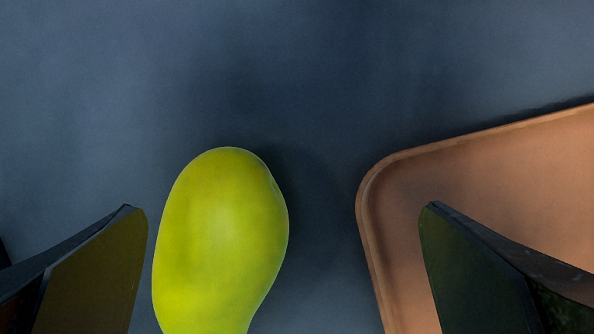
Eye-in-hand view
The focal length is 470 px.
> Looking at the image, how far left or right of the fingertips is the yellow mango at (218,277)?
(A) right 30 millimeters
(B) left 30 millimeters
(B) left 30 millimeters
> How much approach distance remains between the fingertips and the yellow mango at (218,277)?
14 millimeters
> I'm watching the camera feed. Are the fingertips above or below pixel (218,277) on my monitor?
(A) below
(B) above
(B) above
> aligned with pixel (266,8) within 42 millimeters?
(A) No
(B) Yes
(B) Yes
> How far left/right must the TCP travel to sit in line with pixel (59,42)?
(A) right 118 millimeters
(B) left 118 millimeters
(B) left 118 millimeters
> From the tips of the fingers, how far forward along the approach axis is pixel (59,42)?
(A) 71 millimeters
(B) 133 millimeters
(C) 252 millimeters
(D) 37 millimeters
(B) 133 millimeters
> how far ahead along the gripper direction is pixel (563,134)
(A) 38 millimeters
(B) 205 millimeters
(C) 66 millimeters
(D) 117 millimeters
(C) 66 millimeters
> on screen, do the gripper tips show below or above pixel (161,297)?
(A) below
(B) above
(B) above
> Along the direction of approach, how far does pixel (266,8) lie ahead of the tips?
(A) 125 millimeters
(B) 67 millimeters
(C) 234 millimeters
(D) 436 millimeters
(A) 125 millimeters
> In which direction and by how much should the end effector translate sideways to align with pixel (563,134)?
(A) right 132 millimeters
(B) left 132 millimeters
(A) right 132 millimeters
